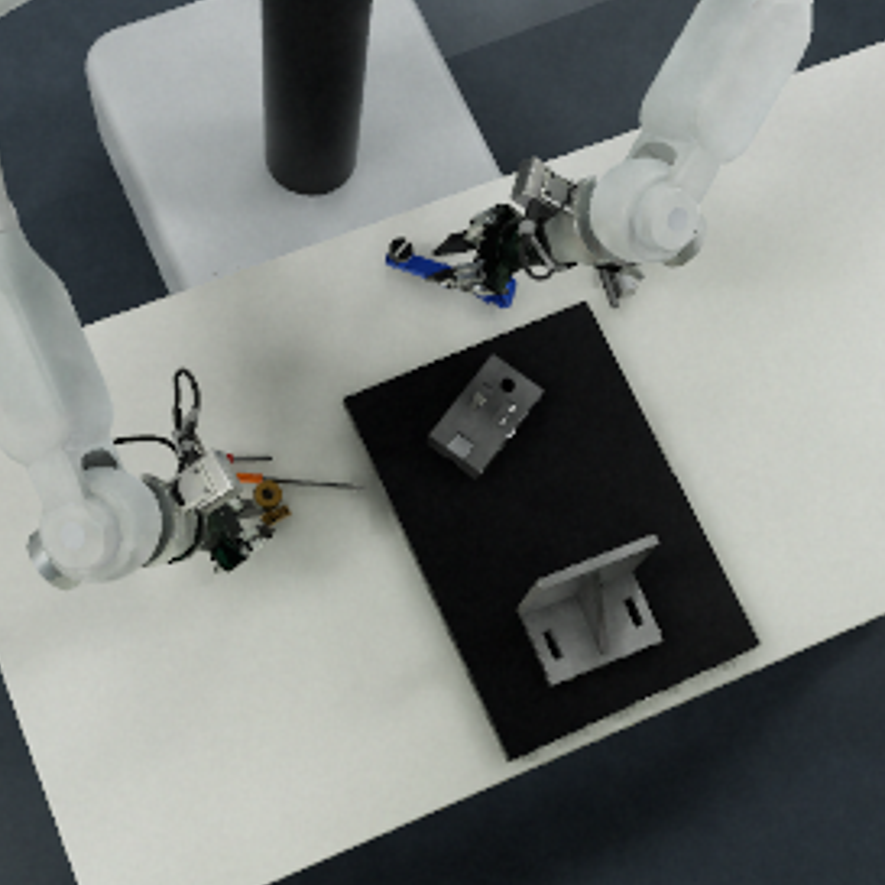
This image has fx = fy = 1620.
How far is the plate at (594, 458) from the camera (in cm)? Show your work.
Real size ≈ 39.9 cm
Edge pixels: (468, 347), (634, 703)
Size in the image = √((634 − 468)² + (703 − 347)²) = 393 px
Distance from the camera = focal length × real size / size in the image = 1620 × 39.9 / 393 = 164.5 cm
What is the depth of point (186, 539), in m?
1.413
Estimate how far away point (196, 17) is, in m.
2.304
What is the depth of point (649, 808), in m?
2.296
